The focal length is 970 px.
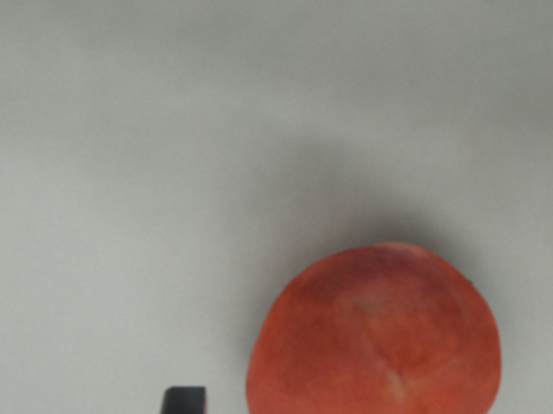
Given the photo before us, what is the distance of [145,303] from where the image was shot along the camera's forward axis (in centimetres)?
22.2

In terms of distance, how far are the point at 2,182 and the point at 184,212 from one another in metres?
0.041

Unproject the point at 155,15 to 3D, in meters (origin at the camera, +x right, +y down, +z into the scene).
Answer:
(-0.026, -0.042, 0.211)

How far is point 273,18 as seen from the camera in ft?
0.698

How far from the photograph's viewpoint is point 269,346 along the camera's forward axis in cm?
18.9

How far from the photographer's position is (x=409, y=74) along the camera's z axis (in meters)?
0.217

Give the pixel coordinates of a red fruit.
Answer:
(389, 325)

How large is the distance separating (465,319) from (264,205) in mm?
56

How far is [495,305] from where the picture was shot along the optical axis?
0.229 metres

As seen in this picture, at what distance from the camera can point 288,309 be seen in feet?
0.609

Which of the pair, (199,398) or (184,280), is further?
(184,280)

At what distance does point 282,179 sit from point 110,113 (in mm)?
41

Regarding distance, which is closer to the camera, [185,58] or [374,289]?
[374,289]

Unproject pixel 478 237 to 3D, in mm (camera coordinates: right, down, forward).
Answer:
(47, 7, 225)

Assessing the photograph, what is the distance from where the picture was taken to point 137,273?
221 millimetres

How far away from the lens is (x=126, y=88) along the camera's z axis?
213mm

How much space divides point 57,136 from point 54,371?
55 mm
